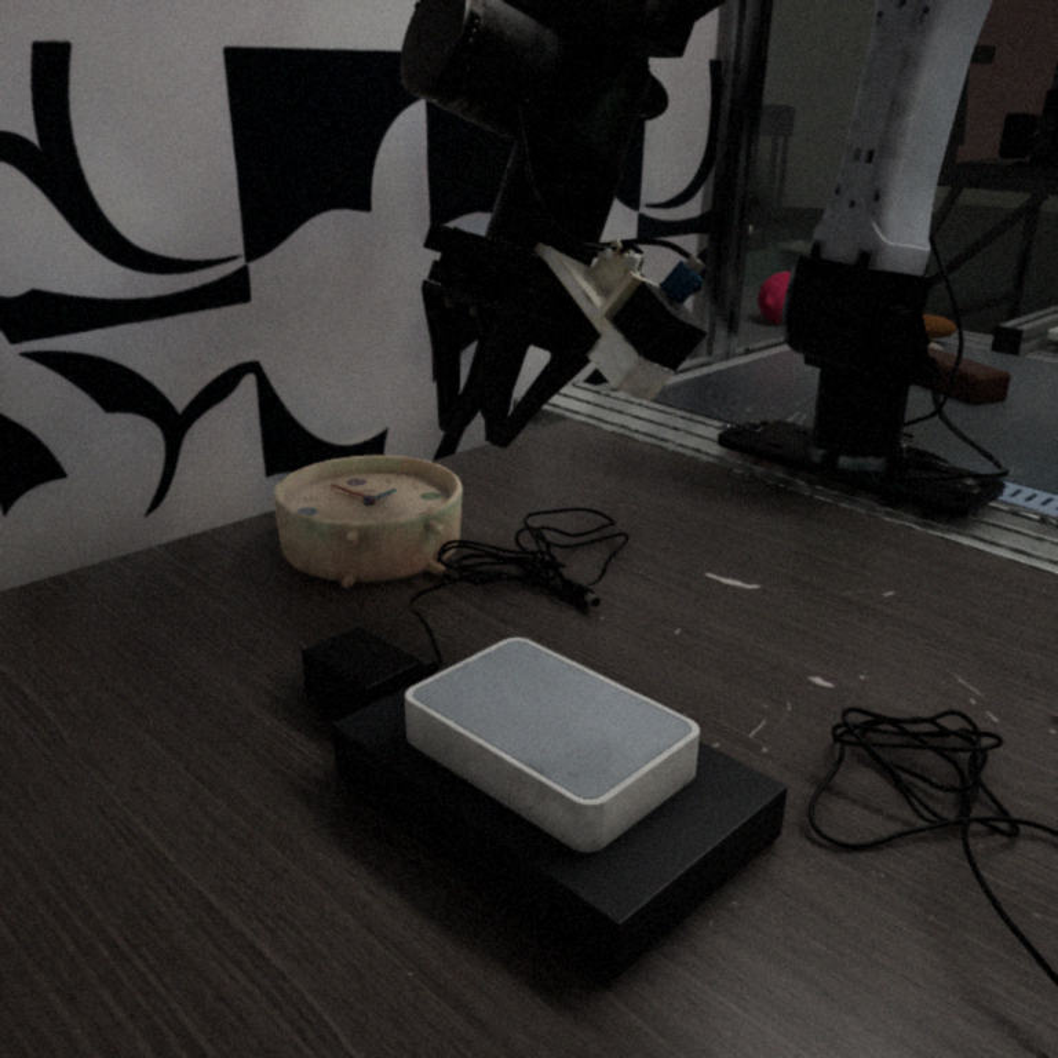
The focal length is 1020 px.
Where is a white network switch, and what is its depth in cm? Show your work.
Location: (562, 747)
Edge pixels: (424, 680), (663, 800)
Size in pixels = √((663 − 424)² + (800 − 680)²) = 267 px
Real size ≈ 10.8 cm
Depth = focal length × real size / size in pixels = 1020 × 10.8 / 267 = 41.3 cm
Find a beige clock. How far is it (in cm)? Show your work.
Location: (357, 506)
Edge pixels: (278, 532), (461, 507)
Size in pixels = √((461 − 278)² + (532 − 507)²) = 185 px
Real size ≈ 11.0 cm
Depth = focal length × real size / size in pixels = 1020 × 11.0 / 185 = 60.6 cm
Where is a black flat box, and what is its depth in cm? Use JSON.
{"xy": [484, 836], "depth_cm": 37.3}
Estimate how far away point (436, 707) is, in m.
0.402
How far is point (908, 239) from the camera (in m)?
0.662
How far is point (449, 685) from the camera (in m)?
0.417
